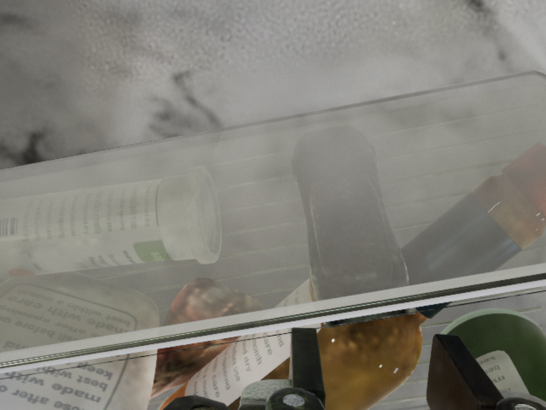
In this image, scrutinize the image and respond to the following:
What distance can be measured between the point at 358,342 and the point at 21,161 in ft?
0.473

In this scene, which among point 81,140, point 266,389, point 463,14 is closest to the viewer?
point 266,389

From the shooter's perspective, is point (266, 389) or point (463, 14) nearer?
point (266, 389)

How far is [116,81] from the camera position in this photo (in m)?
0.209

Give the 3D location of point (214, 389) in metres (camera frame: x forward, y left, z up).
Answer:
(0.209, 0.021, -0.067)

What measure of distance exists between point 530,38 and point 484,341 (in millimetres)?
111

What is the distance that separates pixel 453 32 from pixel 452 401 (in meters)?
0.124

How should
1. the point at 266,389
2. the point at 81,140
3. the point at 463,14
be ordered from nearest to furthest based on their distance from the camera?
1. the point at 266,389
2. the point at 463,14
3. the point at 81,140

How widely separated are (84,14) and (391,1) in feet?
0.347

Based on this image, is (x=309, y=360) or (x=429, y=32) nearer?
(x=309, y=360)

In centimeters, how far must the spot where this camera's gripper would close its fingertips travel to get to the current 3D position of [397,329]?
2.8

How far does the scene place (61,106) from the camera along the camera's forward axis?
214 millimetres

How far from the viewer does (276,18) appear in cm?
19.8

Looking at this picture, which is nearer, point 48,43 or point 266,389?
point 266,389

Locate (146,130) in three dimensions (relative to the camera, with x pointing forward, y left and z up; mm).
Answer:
(216, 48, 28)

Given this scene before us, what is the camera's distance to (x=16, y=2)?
0.654 feet

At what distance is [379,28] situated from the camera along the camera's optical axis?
0.198m

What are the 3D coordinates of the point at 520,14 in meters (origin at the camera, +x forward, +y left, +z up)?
(0.194, -0.085, 0.065)

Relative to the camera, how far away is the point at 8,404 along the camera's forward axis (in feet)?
0.530

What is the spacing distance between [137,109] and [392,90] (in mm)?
94

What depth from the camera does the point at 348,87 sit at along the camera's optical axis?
0.207m

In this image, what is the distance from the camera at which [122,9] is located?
0.199 metres

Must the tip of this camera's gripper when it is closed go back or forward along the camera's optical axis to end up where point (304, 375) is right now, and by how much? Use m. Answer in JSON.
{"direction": "back", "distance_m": 0.031}

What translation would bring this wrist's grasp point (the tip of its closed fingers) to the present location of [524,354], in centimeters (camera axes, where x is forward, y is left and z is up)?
(3.8, -6.2, -0.8)

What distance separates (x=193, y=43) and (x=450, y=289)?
0.144 meters

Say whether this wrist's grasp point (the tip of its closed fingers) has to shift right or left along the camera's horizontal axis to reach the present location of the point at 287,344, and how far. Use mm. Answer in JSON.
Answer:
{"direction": "left", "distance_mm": 23}

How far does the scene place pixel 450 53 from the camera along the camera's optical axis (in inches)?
7.89
